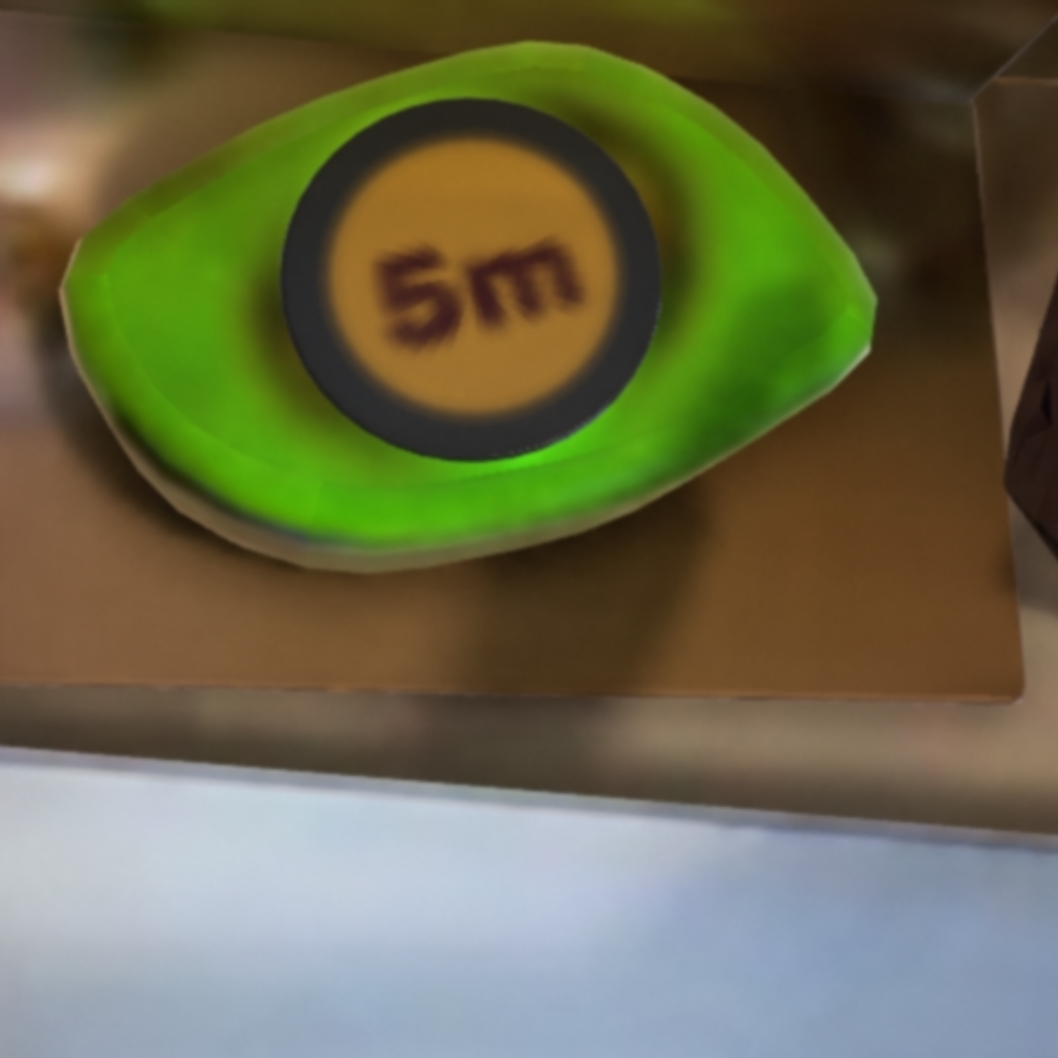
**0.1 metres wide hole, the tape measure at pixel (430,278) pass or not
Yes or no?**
Yes.

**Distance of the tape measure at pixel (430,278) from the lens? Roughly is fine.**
Approx. 0.11 metres.

